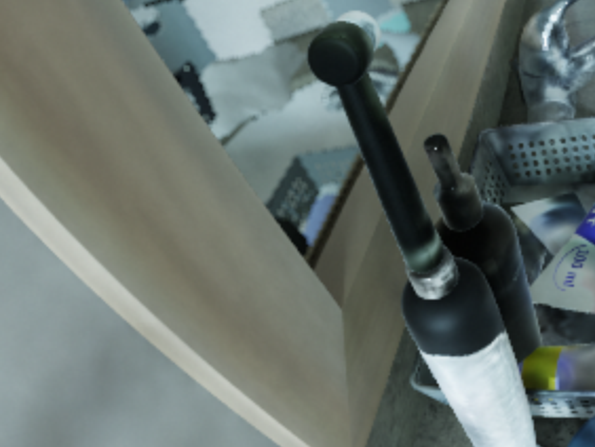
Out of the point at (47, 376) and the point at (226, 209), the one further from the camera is the point at (226, 209).
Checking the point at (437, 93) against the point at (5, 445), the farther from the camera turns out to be the point at (437, 93).
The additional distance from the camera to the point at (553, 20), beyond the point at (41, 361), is 10.5 in.
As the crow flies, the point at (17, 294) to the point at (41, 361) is 0.8 in.
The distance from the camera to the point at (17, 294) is 4.9 in.
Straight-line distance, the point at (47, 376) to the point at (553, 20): 17.9 in.
